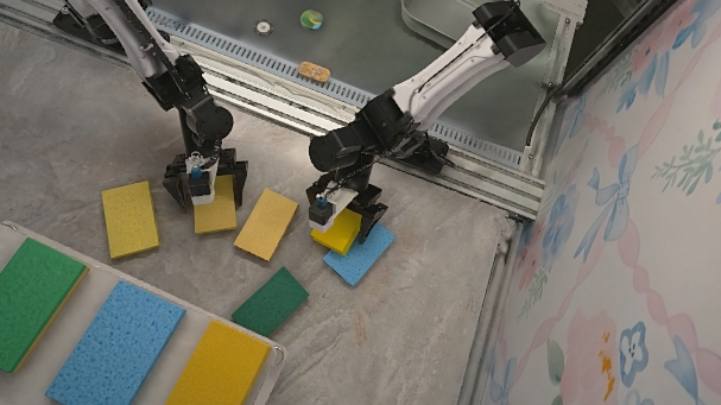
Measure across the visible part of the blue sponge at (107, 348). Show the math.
Actual span ≈ 7.8 cm
Opposite edges: (84, 334), (149, 372)
Span in pixels = √((149 - 84)² + (372 - 334)²) = 75 px
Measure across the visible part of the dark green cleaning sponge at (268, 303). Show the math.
Actual span ≈ 6.7 cm
Opposite edges: (256, 291), (284, 319)
Span in pixels = √((284 - 256)² + (319 - 291)²) = 40 px
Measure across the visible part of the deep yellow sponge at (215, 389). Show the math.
Actual span ≈ 7.0 cm
Opposite edges: (182, 373), (244, 404)
Span in pixels = √((244 - 182)² + (404 - 373)²) = 69 px
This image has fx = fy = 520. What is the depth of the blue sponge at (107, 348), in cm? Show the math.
Distance = focal length · actual span / span in pixels = 520 · 7.8 / 75 = 54.1 cm
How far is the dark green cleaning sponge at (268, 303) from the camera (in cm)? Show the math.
Distance = focal length · actual span / span in pixels = 520 · 6.7 / 40 = 87.1 cm
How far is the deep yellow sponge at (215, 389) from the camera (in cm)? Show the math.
Distance = focal length · actual span / span in pixels = 520 · 7.0 / 69 = 52.8 cm
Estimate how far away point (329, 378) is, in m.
0.881
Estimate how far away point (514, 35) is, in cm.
77.7
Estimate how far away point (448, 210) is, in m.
1.027
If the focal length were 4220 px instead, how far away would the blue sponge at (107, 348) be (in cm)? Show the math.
Distance = focal length · actual span / span in pixels = 4220 · 7.8 / 75 = 438.9 cm
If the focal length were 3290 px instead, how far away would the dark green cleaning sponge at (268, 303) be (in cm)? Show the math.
Distance = focal length · actual span / span in pixels = 3290 · 6.7 / 40 = 551.1 cm
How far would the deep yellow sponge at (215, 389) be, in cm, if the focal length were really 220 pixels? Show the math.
Distance = focal length · actual span / span in pixels = 220 · 7.0 / 69 = 22.3 cm
